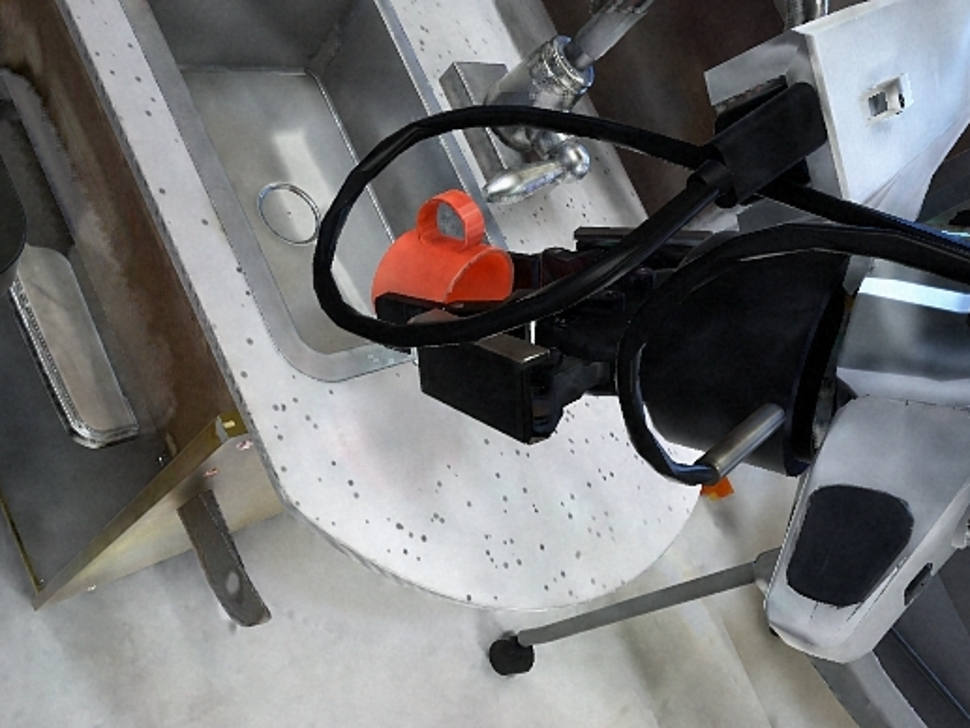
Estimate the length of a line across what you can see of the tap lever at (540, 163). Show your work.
Actual span: about 6.4 cm
Edges: (487, 181), (585, 149)
Span in pixels = sqrt((585 - 487)^2 + (181 - 149)^2) = 103 px
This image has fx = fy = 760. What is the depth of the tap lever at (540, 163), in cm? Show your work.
Depth = focal length * actual span / span in pixels = 760 * 6.4 / 103 = 47.2 cm
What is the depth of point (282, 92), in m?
0.500
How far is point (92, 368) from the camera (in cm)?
43.6
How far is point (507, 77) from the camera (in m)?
0.460
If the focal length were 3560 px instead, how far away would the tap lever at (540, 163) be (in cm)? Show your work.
Depth = focal length * actual span / span in pixels = 3560 * 6.4 / 103 = 221.2 cm
